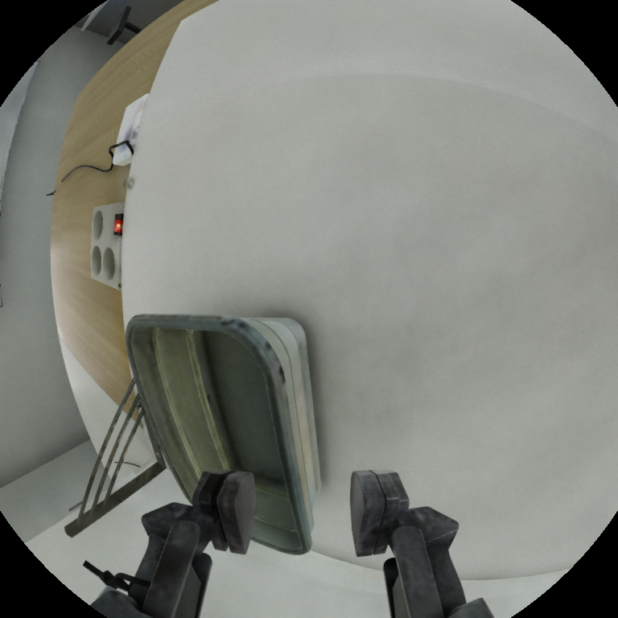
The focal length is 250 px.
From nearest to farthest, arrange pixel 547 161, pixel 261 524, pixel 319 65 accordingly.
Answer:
pixel 547 161
pixel 319 65
pixel 261 524

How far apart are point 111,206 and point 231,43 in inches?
8.20

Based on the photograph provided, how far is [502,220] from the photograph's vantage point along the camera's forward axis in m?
0.094

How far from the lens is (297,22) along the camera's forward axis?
0.329 ft

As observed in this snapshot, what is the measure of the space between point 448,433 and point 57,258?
761mm

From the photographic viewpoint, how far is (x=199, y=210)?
0.524 ft

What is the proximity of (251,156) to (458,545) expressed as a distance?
0.359 m

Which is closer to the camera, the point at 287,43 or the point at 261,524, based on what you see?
the point at 287,43

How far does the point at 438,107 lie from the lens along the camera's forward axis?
0.091 metres

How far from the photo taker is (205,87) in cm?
13.9

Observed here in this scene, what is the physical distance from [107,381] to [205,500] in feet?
1.399

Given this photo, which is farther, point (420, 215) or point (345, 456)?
point (345, 456)

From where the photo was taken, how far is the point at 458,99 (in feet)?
0.280

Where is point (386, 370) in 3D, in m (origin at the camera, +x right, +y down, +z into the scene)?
(0.042, 0.034, 0.132)

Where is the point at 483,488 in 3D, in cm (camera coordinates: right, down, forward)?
(12.4, 12.8, 11.8)

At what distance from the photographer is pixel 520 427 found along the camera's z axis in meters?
0.105

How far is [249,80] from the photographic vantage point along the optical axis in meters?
0.125
